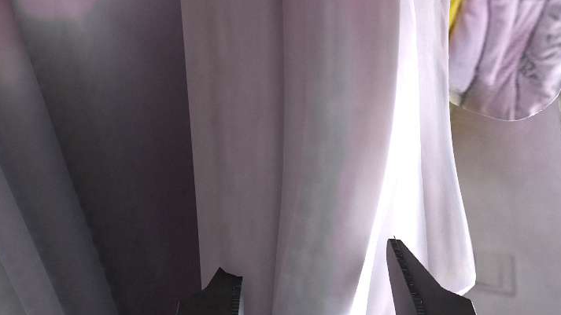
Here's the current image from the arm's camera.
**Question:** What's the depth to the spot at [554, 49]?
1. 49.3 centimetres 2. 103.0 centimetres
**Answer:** 2. 103.0 centimetres

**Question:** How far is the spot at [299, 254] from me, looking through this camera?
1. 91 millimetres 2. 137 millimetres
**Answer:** 2. 137 millimetres

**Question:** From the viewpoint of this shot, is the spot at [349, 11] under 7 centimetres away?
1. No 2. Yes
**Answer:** 1. No

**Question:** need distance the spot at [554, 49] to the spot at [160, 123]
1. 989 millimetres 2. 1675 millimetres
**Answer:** 1. 989 millimetres

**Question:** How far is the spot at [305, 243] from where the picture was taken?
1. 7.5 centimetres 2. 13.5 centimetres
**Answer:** 2. 13.5 centimetres

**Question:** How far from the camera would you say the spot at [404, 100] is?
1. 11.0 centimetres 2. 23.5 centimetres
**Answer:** 2. 23.5 centimetres

